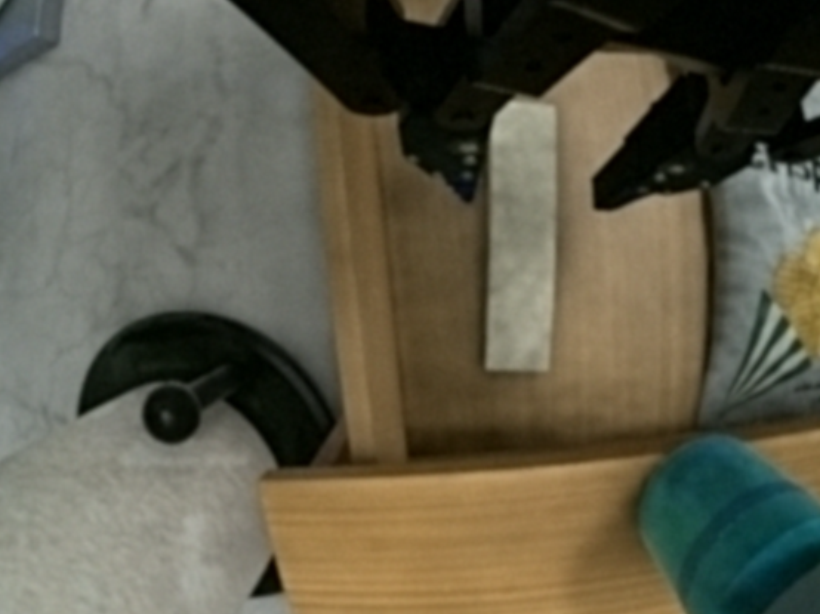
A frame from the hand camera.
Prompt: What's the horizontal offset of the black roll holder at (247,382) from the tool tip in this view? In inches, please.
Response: left 5.8

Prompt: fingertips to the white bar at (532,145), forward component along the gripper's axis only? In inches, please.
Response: 1.0

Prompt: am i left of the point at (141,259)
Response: No.

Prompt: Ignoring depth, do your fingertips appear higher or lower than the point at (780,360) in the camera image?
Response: Higher.

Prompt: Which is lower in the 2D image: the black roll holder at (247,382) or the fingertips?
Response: The black roll holder at (247,382).

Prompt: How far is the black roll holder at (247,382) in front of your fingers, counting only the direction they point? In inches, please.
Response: 3.8

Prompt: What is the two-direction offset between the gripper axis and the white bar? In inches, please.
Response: right 0.3 and up 1.2

